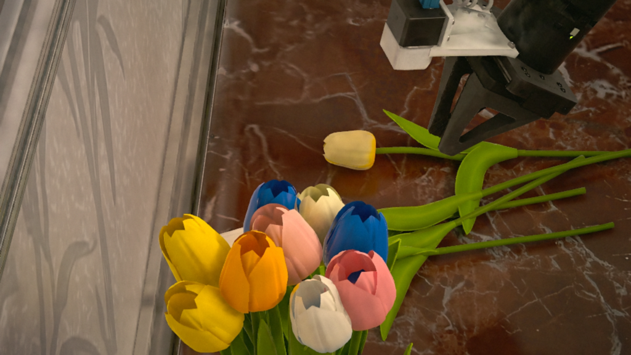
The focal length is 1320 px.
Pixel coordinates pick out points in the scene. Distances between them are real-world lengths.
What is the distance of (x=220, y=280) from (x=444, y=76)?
367 millimetres

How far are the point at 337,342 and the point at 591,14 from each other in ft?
1.19

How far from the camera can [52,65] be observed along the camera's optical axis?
2.394ft

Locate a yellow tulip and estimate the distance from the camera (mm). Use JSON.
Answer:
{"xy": [194, 304], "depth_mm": 711}

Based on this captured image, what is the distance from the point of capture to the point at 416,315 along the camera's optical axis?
3.493ft

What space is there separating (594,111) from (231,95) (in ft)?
1.12

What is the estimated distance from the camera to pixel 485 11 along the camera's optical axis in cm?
93.8

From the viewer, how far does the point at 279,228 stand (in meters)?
0.70

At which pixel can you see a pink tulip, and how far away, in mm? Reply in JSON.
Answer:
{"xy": [363, 304], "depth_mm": 686}

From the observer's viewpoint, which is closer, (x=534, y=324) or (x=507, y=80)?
(x=507, y=80)

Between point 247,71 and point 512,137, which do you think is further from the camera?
point 247,71

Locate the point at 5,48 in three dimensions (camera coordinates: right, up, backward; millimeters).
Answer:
(-167, 69, -712)

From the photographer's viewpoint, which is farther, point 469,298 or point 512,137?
point 512,137

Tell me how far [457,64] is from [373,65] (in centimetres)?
30.4

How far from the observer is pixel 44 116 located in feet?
2.33

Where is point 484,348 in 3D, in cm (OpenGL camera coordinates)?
(13.2, -13.4, -103.8)

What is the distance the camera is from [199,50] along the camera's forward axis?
1.36 meters

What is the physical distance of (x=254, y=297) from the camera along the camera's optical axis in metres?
0.68

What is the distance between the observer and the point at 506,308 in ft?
3.49
